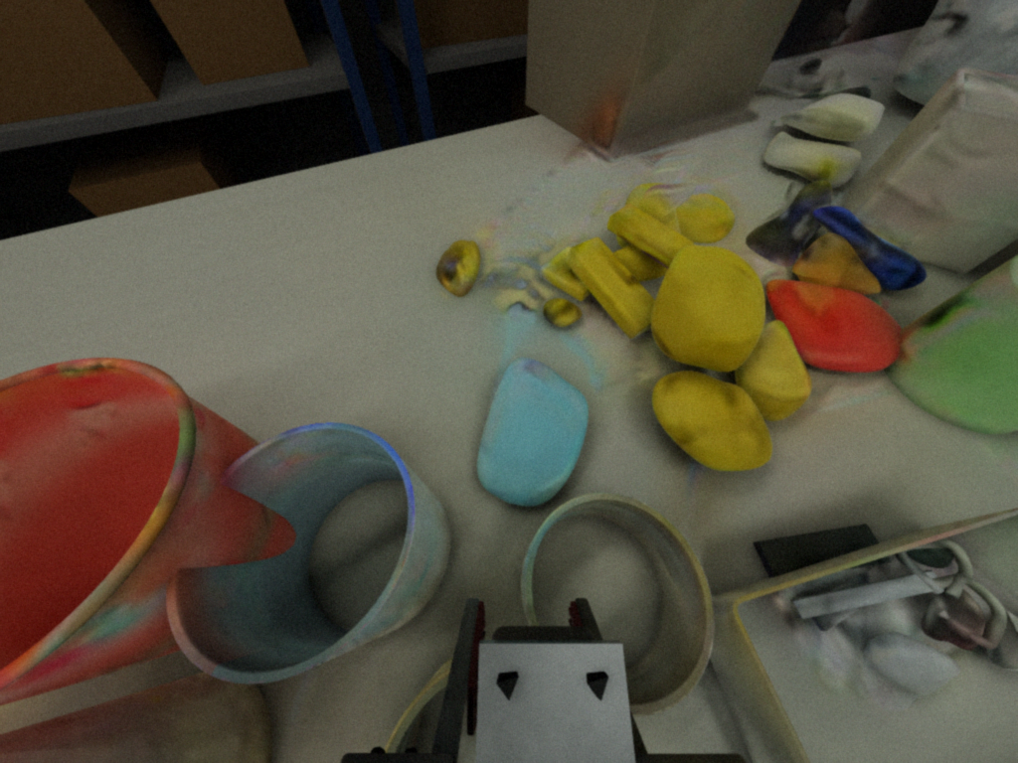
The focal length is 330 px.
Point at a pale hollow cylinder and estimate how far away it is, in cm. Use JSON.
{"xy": [259, 599], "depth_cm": 16.0}
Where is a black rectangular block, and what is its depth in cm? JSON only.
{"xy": [806, 548], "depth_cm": 20.8}
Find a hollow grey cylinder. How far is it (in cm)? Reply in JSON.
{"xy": [680, 646], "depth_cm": 16.3}
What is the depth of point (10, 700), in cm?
10.7
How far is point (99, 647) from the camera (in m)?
0.114
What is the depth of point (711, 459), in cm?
21.3
